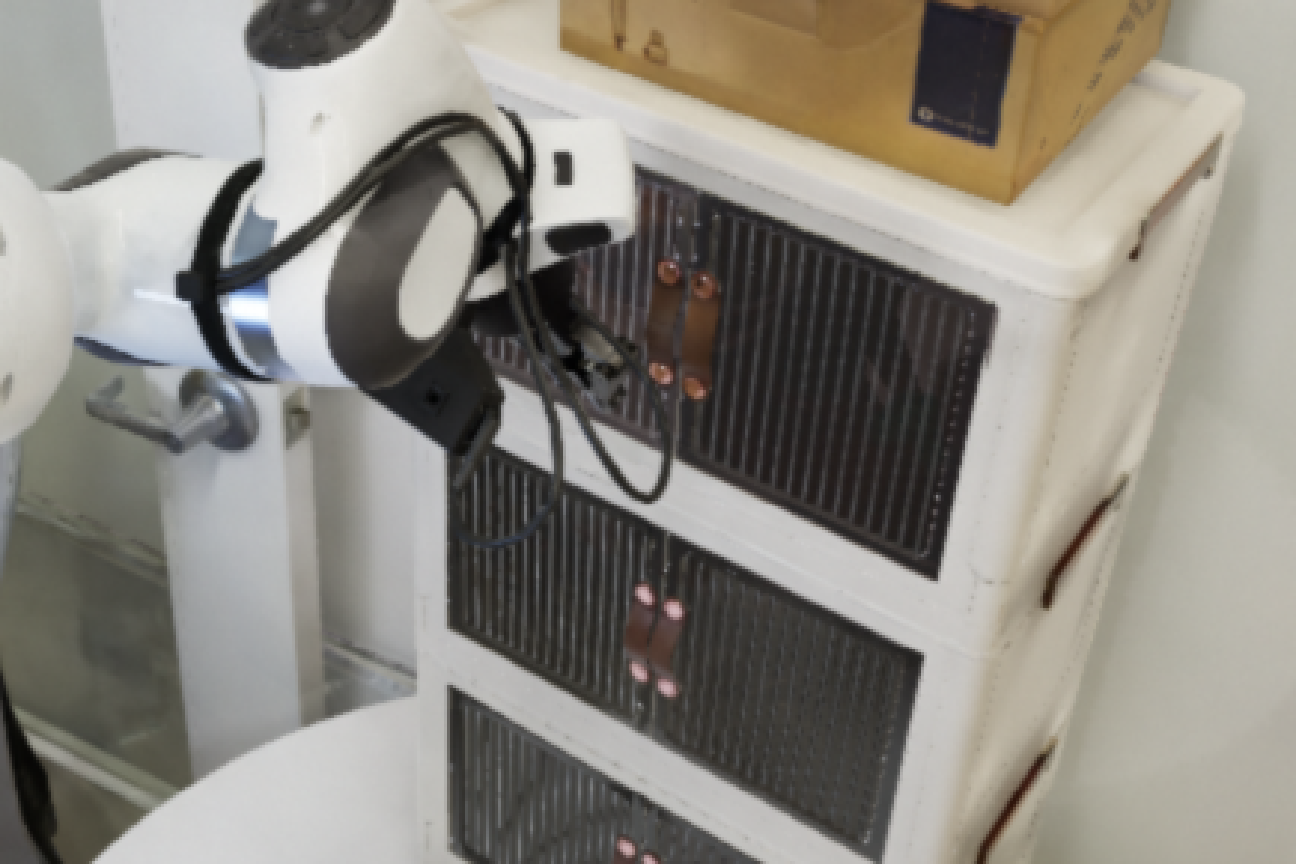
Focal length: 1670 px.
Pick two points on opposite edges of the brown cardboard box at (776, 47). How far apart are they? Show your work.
True span ≈ 37.9 cm
Edges: (560, 47), (1158, 47)
Apparent span = 1158 − 560 = 598 px
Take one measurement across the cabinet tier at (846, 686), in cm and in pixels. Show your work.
True span ≈ 48.8 cm
Edges: (453, 670), (1074, 696)
Apparent span = √((1074 − 453)² + (696 − 670)²) = 622 px
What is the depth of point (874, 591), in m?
1.053
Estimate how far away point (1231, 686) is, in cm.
139.9
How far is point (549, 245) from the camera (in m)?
0.819
